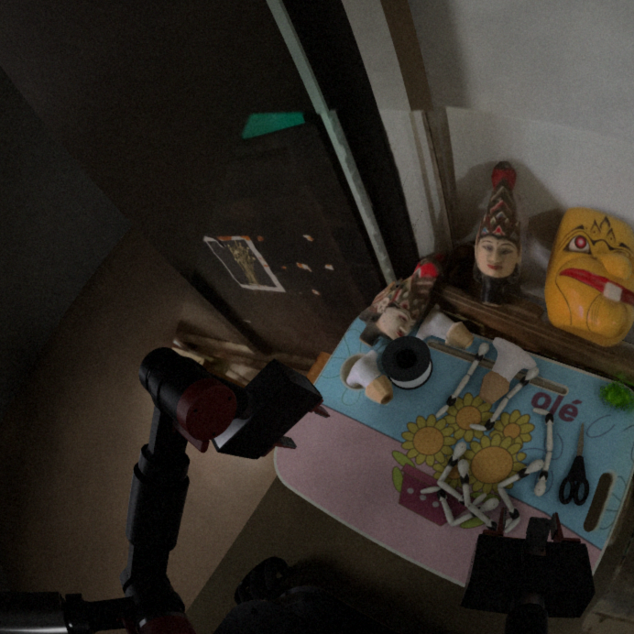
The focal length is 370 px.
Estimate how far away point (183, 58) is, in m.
0.422
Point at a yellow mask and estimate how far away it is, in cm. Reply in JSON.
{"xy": [583, 273], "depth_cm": 46.1}
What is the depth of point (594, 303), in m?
0.454
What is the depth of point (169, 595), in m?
0.278
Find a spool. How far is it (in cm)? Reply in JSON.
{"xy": [405, 374], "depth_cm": 59.9}
